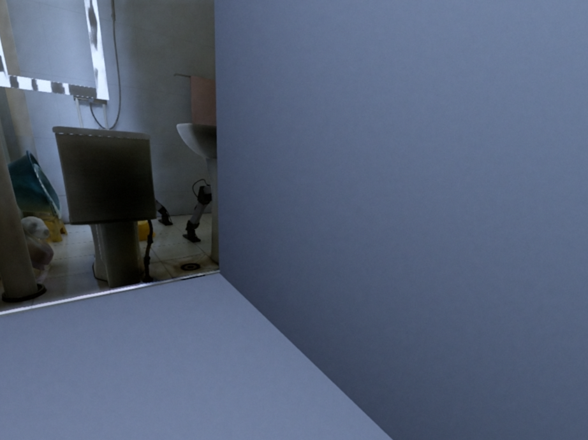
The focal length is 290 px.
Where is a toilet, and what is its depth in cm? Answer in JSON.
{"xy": [115, 200], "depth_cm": 136.7}
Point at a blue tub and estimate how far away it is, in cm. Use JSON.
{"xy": [44, 181], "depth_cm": 211.2}
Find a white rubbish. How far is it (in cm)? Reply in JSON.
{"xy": [31, 226], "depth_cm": 153.3}
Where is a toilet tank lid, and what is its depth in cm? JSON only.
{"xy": [120, 134], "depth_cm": 129.7}
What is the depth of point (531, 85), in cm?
46.5
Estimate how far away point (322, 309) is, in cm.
98.7
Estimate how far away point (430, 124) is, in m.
0.604
